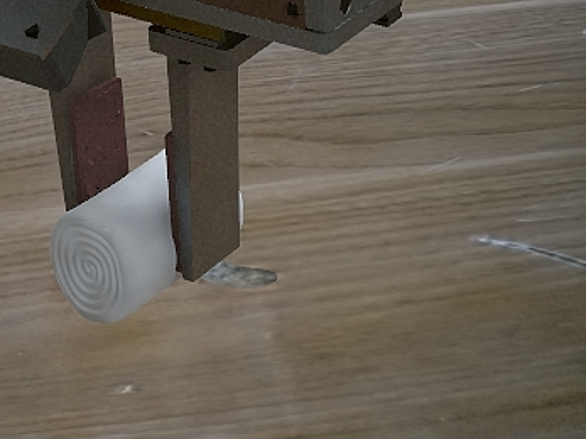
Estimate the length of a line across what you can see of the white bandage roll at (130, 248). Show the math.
Real size ≈ 3.2 cm
Edges: (96, 194), (160, 293)
Apparent size = sqrt((160 - 96)^2 + (293 - 194)^2) = 118 px
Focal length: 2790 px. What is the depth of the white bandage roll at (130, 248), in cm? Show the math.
Distance = focal length * real size / apparent size = 2790 * 3.2 / 118 = 75.7 cm
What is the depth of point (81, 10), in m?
0.702
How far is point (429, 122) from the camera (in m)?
0.980
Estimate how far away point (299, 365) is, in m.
0.861
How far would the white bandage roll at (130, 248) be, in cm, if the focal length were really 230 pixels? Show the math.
Distance = focal length * real size / apparent size = 230 * 3.2 / 118 = 6.2 cm
